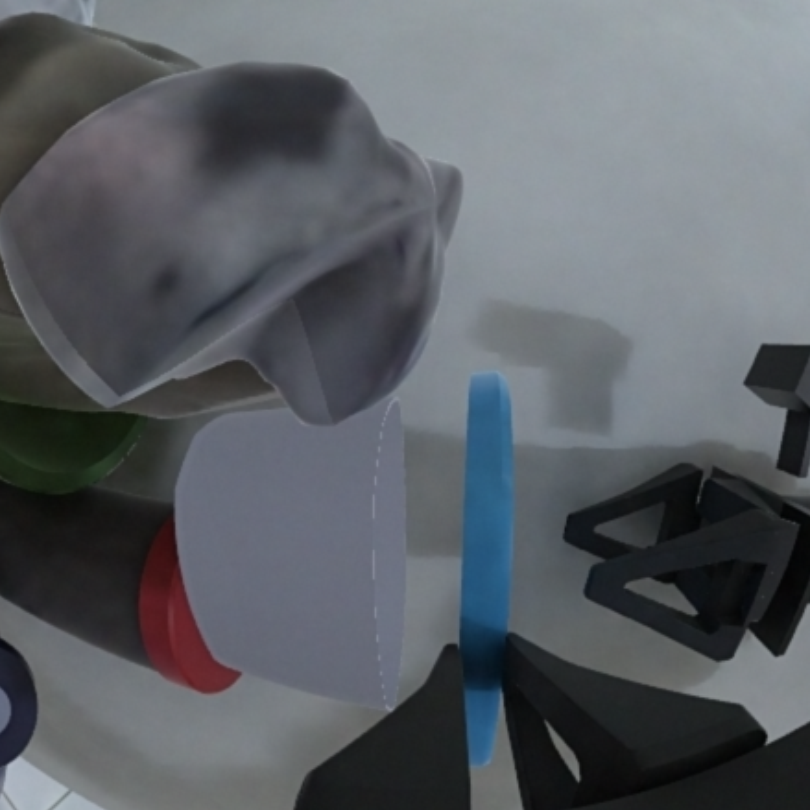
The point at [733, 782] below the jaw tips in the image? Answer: Yep.
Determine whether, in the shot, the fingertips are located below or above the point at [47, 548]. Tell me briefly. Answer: In the shot, the fingertips are below the point at [47, 548].
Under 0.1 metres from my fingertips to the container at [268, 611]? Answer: Yep
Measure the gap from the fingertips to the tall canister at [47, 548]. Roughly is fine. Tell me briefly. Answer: About 0.19 metres.
